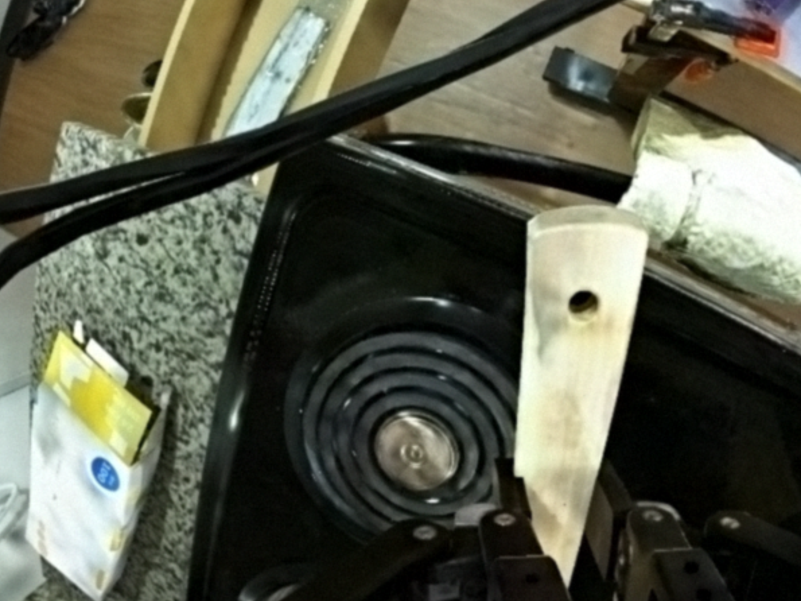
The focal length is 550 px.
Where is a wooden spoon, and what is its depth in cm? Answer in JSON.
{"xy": [587, 351], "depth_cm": 12.7}
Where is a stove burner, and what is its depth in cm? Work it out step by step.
Position in the image: (416, 461)
Opposite edges: (335, 358), (485, 492)
Size in the image = √((485 - 335)² + (492 - 358)²) = 201 px
Real size ≈ 12.1 cm
Distance = focal length × real size / size in the image = 550 × 12.1 / 201 = 33.1 cm
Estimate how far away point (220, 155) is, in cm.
8.9
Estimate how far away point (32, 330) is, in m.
0.45
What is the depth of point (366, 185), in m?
0.29
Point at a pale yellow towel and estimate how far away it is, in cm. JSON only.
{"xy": [723, 240], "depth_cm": 33.0}
